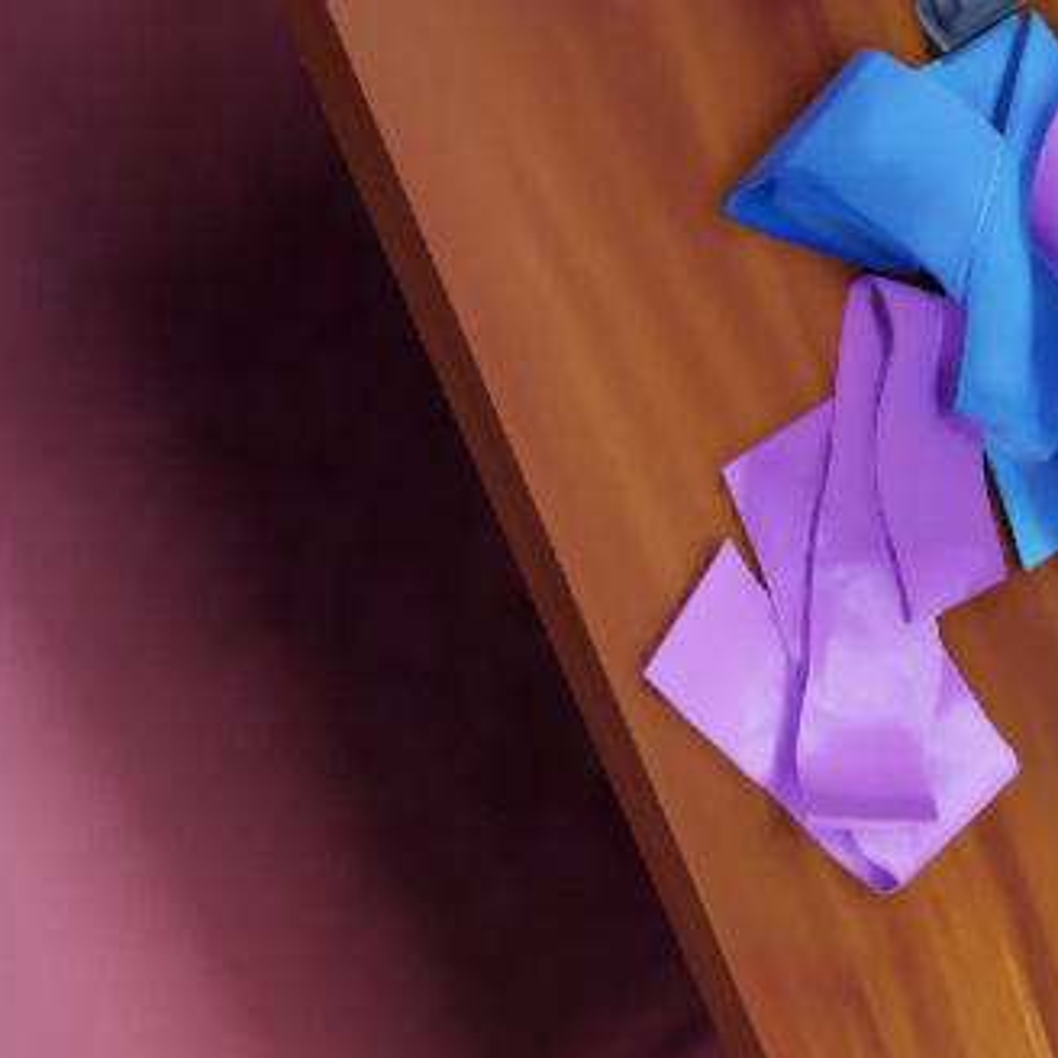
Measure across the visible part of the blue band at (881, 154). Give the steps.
Physical span ≈ 5.8 cm
Endpoints: (842, 260), (913, 71)
Span in pixels = sqrt((913 - 842)^2 + (260 - 71)^2) = 202 px
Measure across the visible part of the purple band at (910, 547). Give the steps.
Physical span ≈ 16.7 cm
Endpoints: (886, 828), (932, 294)
Span in pixels = sqrt((932 - 886)^2 + (828 - 294)^2) = 536 px
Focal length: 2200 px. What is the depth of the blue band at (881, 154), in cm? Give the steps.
Distance from the camera = focal length * physical span / span in pixels = 2200 * 5.8 / 202 = 63.2 cm
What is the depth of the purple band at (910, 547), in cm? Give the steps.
Distance from the camera = focal length * physical span / span in pixels = 2200 * 16.7 / 536 = 68.5 cm
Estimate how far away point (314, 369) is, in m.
1.411
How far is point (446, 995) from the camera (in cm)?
155.2
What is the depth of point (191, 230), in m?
1.355
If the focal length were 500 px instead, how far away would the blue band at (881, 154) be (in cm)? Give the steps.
Distance from the camera = focal length * physical span / span in pixels = 500 * 5.8 / 202 = 14.4 cm
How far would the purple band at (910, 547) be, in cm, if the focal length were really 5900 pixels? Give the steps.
Distance from the camera = focal length * physical span / span in pixels = 5900 * 16.7 / 536 = 183.8 cm
